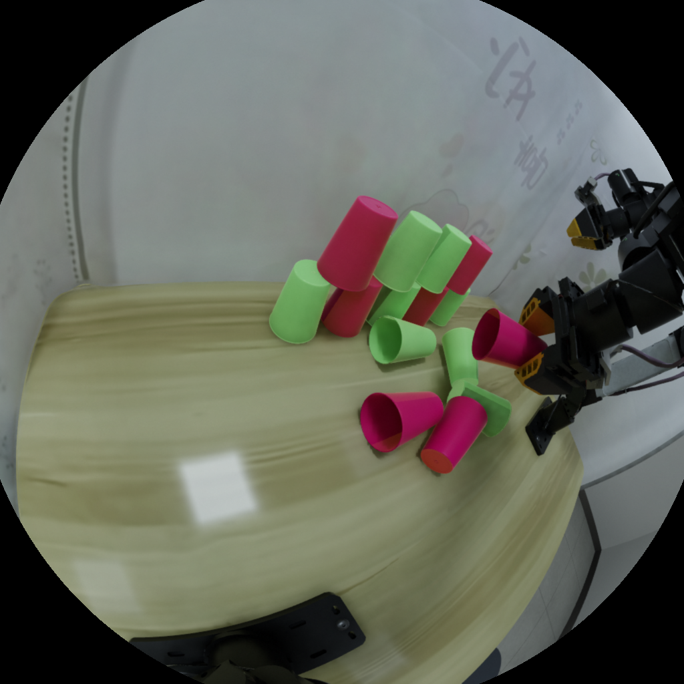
Checking the green cup seen at <393, 342> against the pink cup seen at <502, 330>, the farther from the camera turns out to be the green cup.
The distance from the camera to the point at <491, 338> is 10.7 inches.
Relative to the camera, the point at <411, 320> sits at a depth of 15.4 inches.
